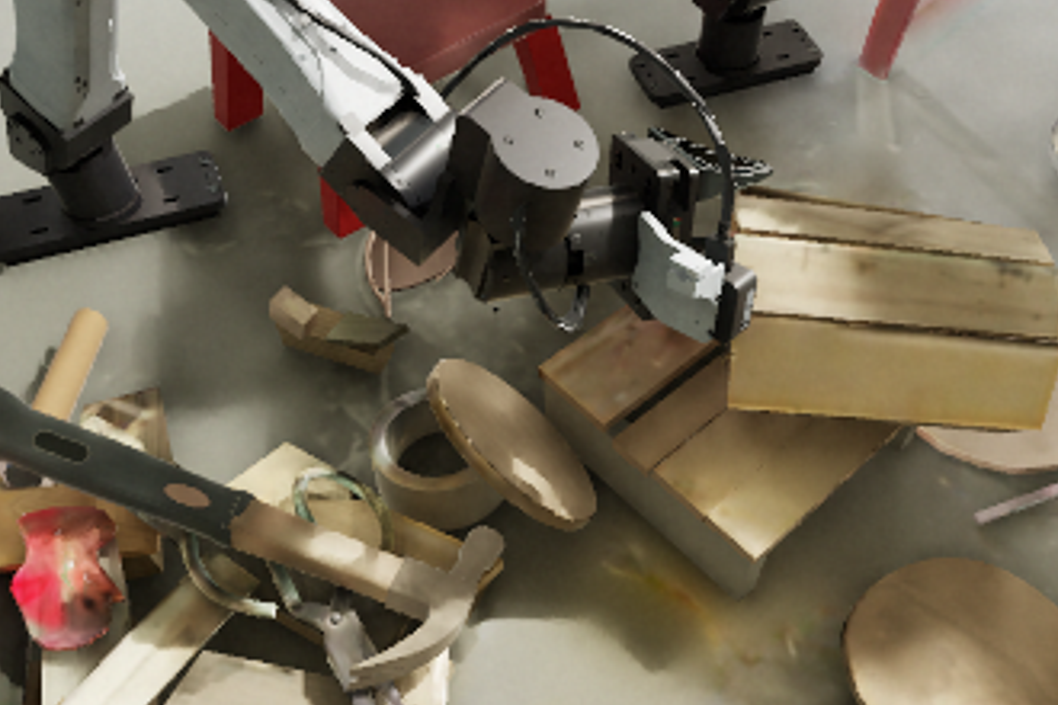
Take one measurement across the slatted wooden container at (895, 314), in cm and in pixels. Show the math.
Actual size ≈ 14.8 cm
Edges: (886, 422), (905, 212)
Apparent size = √((905 - 886)² + (422 - 212)²) = 211 px
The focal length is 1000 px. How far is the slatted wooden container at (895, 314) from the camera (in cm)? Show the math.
Distance = focal length × actual size / apparent size = 1000 × 14.8 / 211 = 70.1 cm
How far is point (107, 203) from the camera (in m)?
0.85
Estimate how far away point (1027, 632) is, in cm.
71.6
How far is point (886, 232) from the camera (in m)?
0.67
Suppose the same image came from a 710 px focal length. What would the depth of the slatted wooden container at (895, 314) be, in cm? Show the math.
Distance = focal length × actual size / apparent size = 710 × 14.8 / 211 = 49.8 cm
